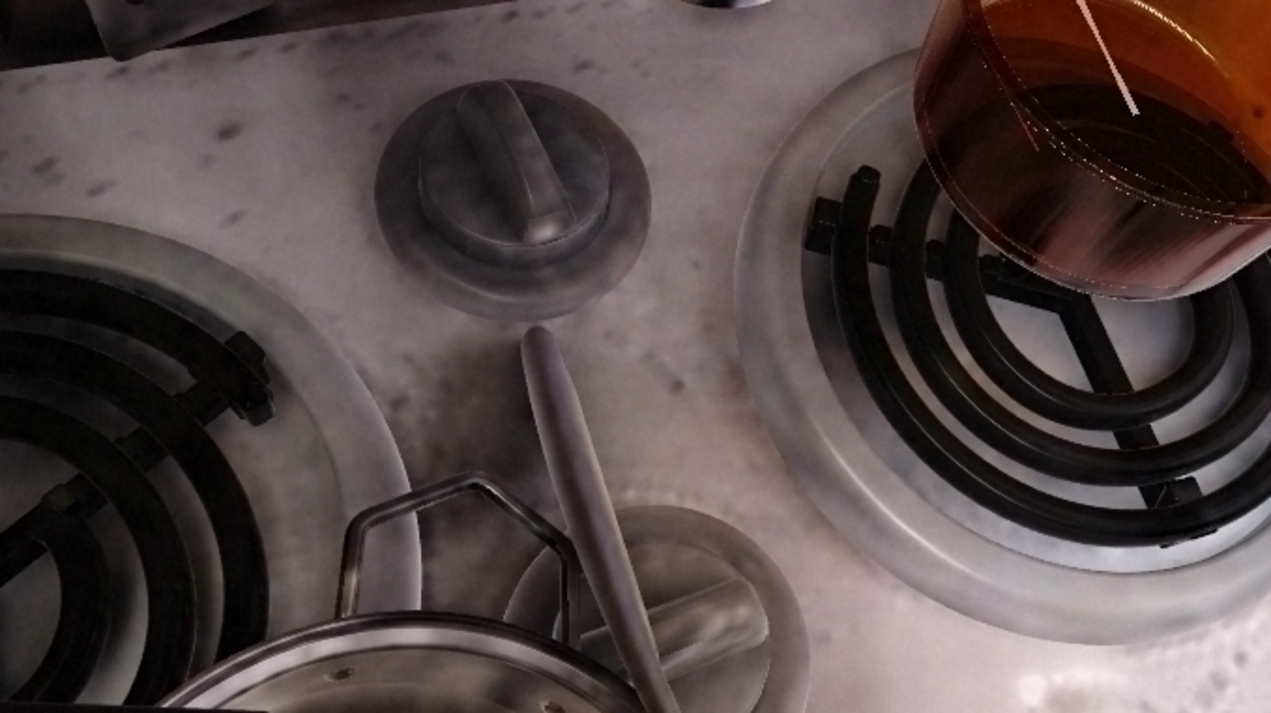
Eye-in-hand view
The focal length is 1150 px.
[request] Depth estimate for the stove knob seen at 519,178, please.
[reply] roughly 20.8 cm
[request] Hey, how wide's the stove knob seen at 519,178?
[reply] roughly 3.7 cm
